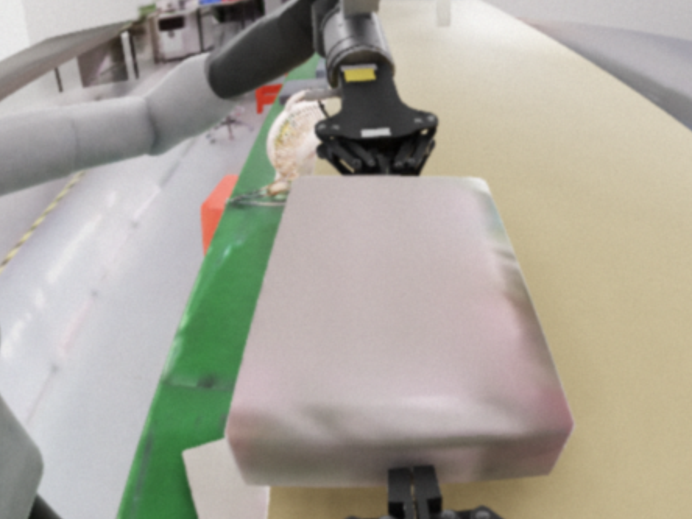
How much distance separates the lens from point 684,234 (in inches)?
13.94

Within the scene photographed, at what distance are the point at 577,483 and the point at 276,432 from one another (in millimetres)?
136

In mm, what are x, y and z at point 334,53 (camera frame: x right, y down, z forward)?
(-12, -173, 407)

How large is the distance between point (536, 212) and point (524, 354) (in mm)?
229

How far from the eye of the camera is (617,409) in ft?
0.74

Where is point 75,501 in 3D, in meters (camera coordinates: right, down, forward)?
(-0.881, 0.758, 1.360)

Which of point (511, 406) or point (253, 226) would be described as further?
point (253, 226)

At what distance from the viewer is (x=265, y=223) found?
1184 millimetres

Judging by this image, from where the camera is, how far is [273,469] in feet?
0.54

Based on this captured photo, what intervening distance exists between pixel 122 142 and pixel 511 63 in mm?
635

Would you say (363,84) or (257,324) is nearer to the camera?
(257,324)

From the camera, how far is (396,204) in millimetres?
284

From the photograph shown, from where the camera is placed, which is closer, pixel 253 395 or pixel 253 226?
pixel 253 395

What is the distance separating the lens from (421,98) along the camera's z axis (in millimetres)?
632

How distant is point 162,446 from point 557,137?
668mm

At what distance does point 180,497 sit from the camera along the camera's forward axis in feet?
2.02

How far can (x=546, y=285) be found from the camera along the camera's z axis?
311mm

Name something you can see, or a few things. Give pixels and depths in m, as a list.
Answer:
- pale rectangular box (373, 343): 0.194 m
